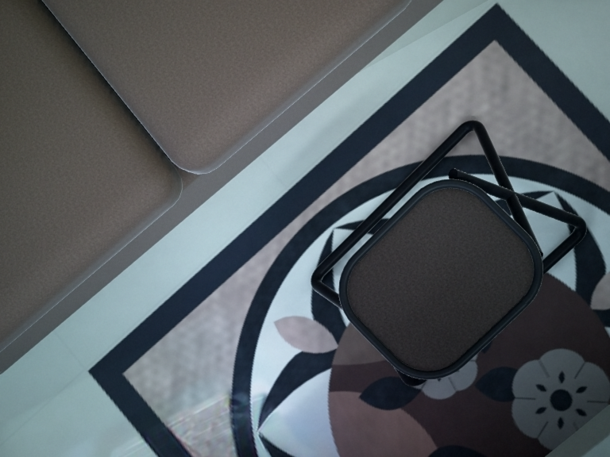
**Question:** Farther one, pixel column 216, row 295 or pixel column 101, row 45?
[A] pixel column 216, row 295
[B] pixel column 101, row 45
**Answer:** A

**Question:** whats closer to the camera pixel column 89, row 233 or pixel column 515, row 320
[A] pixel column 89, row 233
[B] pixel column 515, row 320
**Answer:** A

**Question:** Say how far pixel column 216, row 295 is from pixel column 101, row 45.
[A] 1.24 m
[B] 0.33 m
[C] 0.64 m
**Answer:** C

